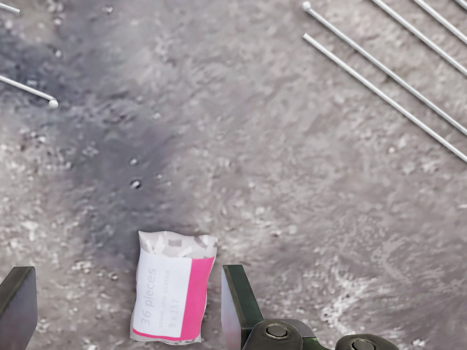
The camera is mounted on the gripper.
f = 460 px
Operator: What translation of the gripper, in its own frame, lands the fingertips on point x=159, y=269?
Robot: 8 mm right; 52 mm down; 119 mm forward.
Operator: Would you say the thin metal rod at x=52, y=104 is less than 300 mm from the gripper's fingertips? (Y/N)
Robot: Y.
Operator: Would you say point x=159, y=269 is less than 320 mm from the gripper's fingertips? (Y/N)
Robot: Y.
